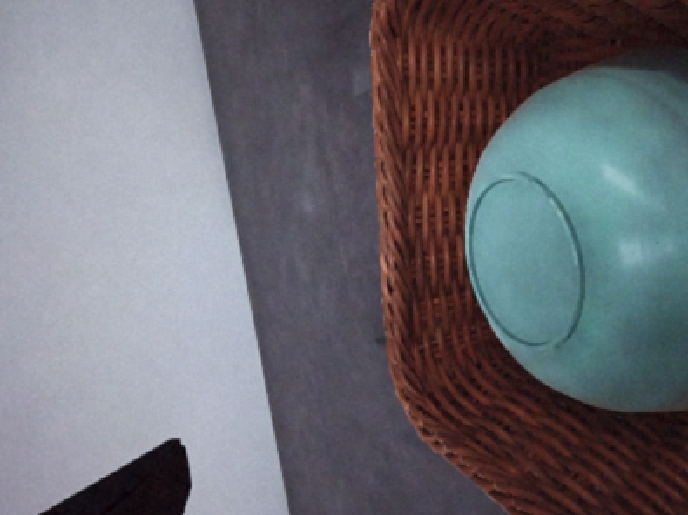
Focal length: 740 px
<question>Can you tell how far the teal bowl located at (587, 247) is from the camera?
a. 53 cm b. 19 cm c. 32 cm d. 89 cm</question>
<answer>b.</answer>
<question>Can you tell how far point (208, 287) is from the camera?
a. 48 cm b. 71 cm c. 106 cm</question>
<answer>b.</answer>
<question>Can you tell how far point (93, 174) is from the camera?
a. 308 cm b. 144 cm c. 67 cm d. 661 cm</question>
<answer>c.</answer>
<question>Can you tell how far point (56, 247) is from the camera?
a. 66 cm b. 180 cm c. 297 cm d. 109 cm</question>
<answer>a.</answer>
